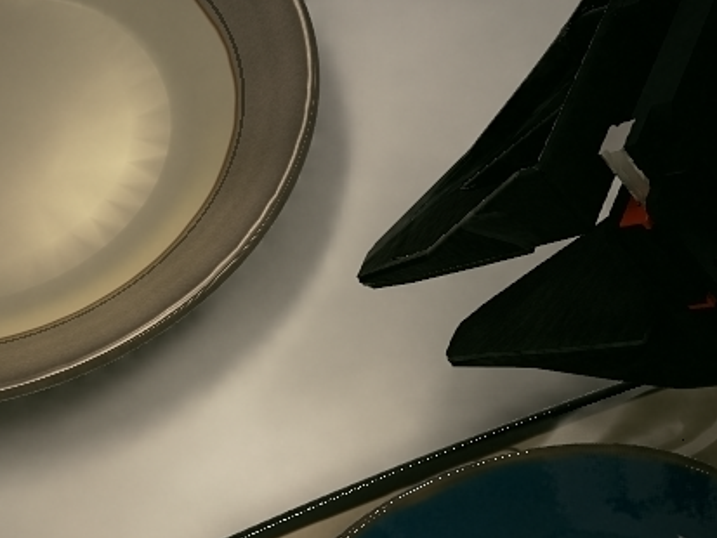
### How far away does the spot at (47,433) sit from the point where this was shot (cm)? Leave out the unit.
49.6

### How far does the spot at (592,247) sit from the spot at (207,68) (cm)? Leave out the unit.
16.3

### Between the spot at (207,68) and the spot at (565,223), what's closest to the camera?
spot at (565,223)

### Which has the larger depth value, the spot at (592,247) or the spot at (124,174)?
spot at (124,174)

